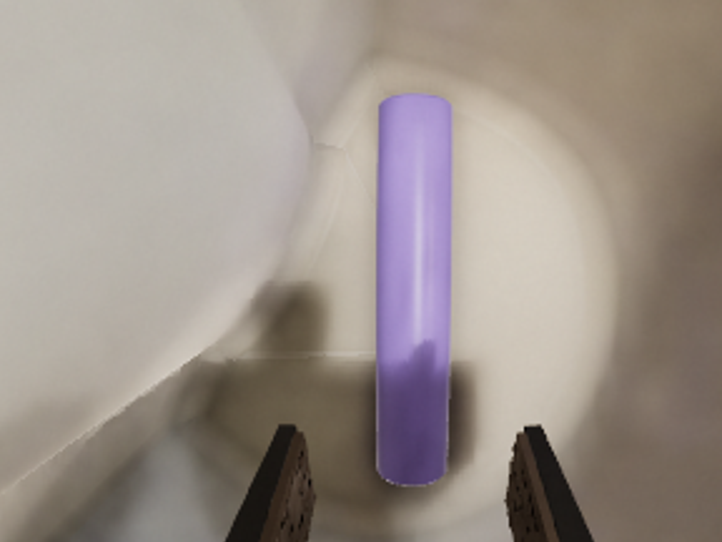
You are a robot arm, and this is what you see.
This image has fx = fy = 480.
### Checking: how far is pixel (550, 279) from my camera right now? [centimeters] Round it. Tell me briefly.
20 centimeters, roughly.

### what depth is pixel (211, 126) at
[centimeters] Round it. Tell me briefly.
Estimated at 8 centimeters.

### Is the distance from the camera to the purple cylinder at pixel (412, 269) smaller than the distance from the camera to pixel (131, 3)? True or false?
False.

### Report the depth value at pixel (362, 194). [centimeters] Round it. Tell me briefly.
21 centimeters.

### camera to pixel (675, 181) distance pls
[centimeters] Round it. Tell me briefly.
Roughly 15 centimeters.

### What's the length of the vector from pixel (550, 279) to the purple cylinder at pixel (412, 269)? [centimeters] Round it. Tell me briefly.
Somewhere around 7 centimeters.

